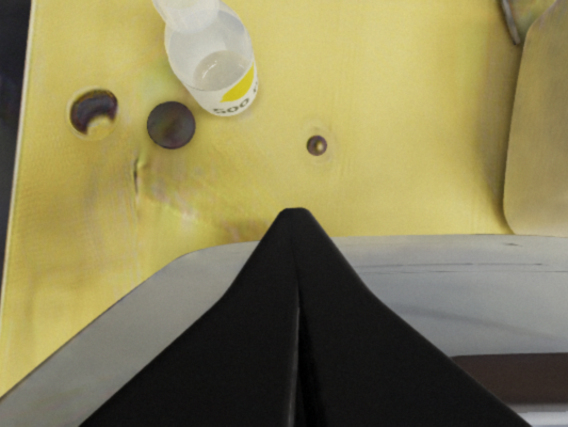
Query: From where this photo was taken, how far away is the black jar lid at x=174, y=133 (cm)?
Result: 48cm
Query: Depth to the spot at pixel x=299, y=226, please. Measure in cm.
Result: 7cm
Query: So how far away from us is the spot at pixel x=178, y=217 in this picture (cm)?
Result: 48cm
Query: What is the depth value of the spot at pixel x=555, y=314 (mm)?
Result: 127mm
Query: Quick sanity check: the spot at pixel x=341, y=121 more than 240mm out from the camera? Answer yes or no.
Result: yes
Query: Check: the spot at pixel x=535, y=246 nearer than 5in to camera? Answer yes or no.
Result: no
